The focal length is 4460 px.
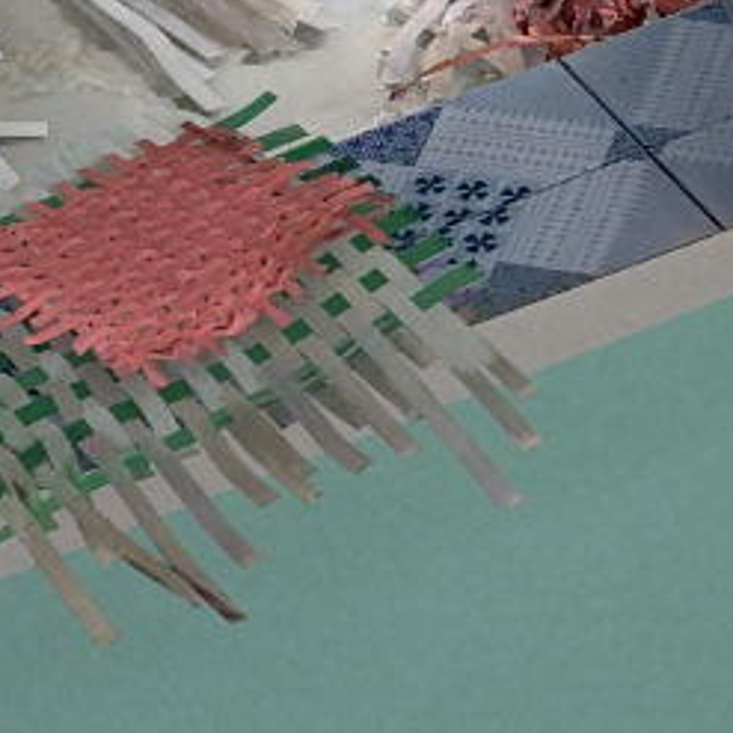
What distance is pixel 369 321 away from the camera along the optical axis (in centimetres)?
309.5

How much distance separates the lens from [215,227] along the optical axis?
3188 millimetres

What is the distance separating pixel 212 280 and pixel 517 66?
1.600 ft

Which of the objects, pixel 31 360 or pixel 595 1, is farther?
pixel 595 1

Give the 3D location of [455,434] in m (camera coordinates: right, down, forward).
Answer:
(0.060, 0.046, 3.010)

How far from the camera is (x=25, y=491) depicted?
3.000 m

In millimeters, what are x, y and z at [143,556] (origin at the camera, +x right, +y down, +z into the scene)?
(-147, 126, 2953)

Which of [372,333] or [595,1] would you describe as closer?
[372,333]

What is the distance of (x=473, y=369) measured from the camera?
3.054m

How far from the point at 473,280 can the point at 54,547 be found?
371 mm

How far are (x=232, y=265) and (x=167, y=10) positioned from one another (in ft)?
1.766

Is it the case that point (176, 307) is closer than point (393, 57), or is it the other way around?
point (176, 307)

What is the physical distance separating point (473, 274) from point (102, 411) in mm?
283

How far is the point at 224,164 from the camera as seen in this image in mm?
3253

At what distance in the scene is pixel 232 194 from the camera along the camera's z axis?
10.561 ft

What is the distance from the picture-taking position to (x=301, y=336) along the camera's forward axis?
121.77 inches

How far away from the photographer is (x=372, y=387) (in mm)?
3054
